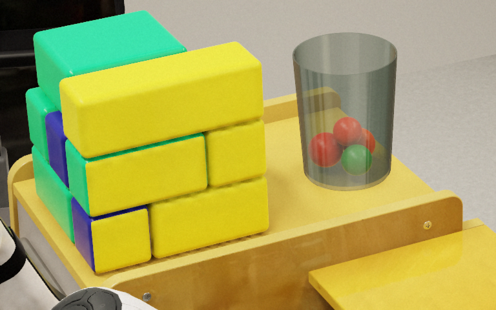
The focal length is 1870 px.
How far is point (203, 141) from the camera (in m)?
1.64
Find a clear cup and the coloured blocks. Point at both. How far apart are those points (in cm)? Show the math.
Clear cup: pixel (345, 124), depth ≈ 173.0 cm
Coloured blocks: pixel (149, 104), depth ≈ 159.8 cm
Gap across the image ≈ 17.5 cm
Depth gap = 173.0 − 159.8 = 13.2 cm
Total distance = √(gap across the image² + depth gap²) = √(17.5² + 13.2²) = 21.9 cm
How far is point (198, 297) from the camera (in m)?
1.64
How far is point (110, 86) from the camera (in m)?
1.59
